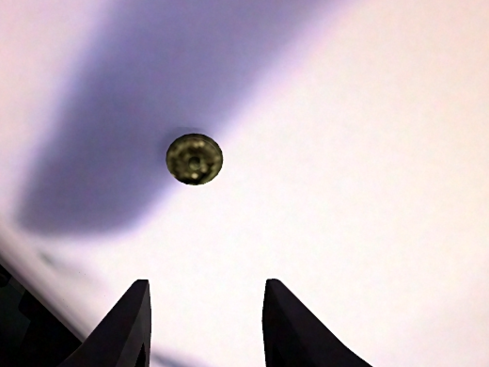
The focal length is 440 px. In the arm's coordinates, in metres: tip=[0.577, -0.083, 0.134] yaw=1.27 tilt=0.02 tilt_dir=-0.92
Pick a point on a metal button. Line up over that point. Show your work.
Metal button: at (189, 166)
Where the gripper would land: (205, 182)
Error right in the picture ≈ -0.005 m
Error up in the picture ≈ 0.011 m
Picture right, in the arm's axes = (cos(yaw), sin(yaw)) = (cos(1.27), sin(1.27)) = (0.296, 0.955)
Picture up, in the arm's axes = (-sin(yaw), cos(yaw)) = (-0.955, 0.296)
Move = error right · picture right + error up · picture up = -0.005 · (0.296, 0.955) + 0.011 · (-0.955, 0.296) = (-0.012, -0.002) m
New position = tip + move = (0.577, -0.083) + (-0.012, -0.002) = (0.565, -0.085) m
Length of the move = √((-0.012)² + (-0.002)²) = 0.012 m
Lined up already (within 0.02 m)? 0.012 < 0.02, so yes
